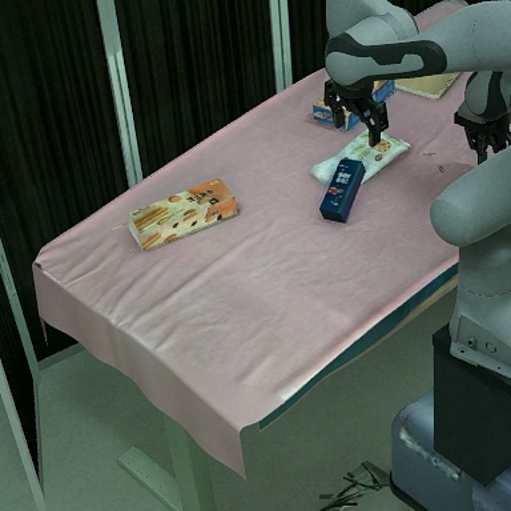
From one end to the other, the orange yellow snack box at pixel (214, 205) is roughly 0.24 m.
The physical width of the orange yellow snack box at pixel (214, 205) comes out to 0.09 m.
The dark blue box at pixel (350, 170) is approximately 0.06 m in width.
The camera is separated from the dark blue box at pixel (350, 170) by 2.82 m.
